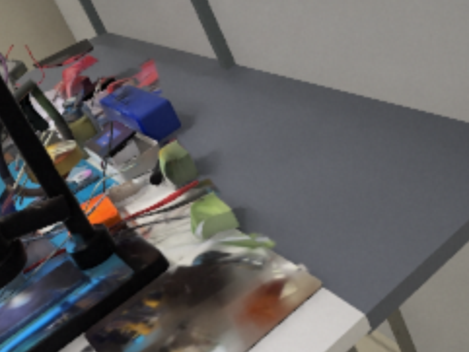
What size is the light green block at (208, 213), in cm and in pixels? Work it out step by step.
Actual span ~ 6.6 cm
Endpoints: (202, 196), (216, 233)
Span in the image = sqrt((216 - 202)**2 + (233 - 196)**2) = 40 px
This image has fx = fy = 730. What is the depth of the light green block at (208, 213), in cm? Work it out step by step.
Distance from the camera = focal length * actual span / span in the image = 730 * 6.6 / 40 = 120.5 cm
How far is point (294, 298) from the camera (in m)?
0.96
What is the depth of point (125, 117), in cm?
159.3
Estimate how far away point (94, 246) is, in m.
1.15
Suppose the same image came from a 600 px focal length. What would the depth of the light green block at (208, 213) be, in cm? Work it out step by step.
Distance from the camera = focal length * actual span / span in the image = 600 * 6.6 / 40 = 99.0 cm
